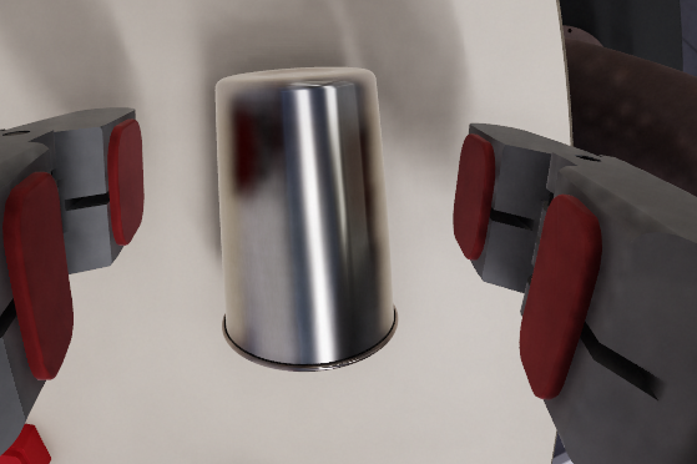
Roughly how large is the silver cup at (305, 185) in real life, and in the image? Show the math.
True size ≈ 8.6 cm
Edges: (302, 67), (311, 371)
Size in pixels = sqrt((311 - 302)^2 + (371 - 67)^2) = 304 px
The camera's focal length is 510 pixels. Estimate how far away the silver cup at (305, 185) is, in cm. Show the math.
Depth = focal length * true size / size in pixels = 510 * 8.6 / 304 = 14.4 cm
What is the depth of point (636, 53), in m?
0.61
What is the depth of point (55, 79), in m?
0.17
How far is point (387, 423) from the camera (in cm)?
24.4
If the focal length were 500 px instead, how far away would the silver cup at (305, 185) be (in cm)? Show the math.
Depth = focal length * true size / size in pixels = 500 * 8.6 / 304 = 14.1 cm
